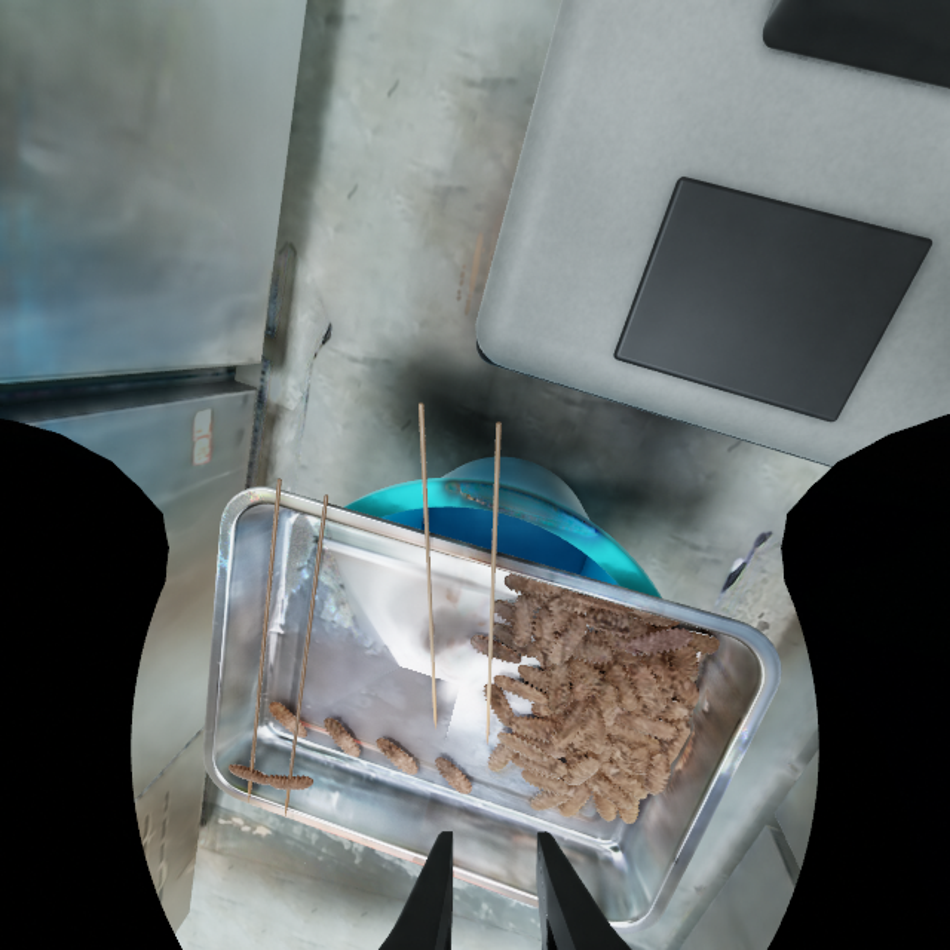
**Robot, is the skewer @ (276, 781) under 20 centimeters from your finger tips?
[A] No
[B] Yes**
A

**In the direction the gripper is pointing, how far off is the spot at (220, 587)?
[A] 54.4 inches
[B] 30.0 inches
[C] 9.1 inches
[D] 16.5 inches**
C

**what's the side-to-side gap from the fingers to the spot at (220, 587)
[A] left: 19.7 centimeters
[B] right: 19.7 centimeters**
A

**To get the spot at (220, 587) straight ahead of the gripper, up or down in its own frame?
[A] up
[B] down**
B

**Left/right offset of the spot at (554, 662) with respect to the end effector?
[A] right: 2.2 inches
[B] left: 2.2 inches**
A

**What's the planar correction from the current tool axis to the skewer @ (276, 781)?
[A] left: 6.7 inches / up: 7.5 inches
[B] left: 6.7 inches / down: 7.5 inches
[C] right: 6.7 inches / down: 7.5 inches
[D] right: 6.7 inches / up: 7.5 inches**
B

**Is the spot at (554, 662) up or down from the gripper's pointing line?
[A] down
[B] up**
A

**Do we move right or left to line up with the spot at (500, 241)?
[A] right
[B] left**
A

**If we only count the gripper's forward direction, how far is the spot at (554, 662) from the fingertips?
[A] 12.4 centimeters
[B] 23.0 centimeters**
B

